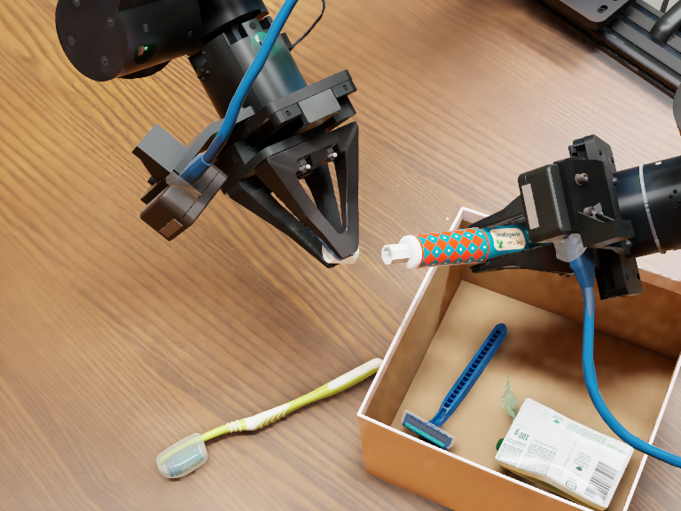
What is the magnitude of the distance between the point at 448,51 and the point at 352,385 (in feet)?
1.155

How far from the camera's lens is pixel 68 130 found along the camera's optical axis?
1.058 meters

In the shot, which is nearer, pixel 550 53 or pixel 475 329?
pixel 475 329

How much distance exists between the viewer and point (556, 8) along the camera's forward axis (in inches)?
42.19

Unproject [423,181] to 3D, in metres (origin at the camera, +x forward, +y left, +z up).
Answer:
(0.999, -0.072, 0.064)

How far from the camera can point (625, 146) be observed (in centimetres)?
100.2

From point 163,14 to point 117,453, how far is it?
380 millimetres

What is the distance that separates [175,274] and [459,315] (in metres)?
0.239

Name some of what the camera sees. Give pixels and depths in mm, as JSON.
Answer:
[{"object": "translucent cap", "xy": [188, 452], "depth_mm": 862}, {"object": "blue razor", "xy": [471, 370], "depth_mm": 889}]

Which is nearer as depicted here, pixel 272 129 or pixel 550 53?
pixel 272 129

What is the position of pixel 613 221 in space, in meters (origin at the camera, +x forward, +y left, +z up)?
(0.644, -0.152, 0.019)

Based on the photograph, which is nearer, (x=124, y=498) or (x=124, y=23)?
(x=124, y=23)

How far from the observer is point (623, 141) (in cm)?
100.6

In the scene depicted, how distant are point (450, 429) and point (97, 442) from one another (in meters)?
0.270

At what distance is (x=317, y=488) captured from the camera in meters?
0.859

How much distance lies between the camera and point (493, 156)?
39.66 inches

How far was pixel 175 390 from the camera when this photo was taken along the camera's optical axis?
35.83 inches

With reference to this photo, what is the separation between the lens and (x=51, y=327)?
949mm
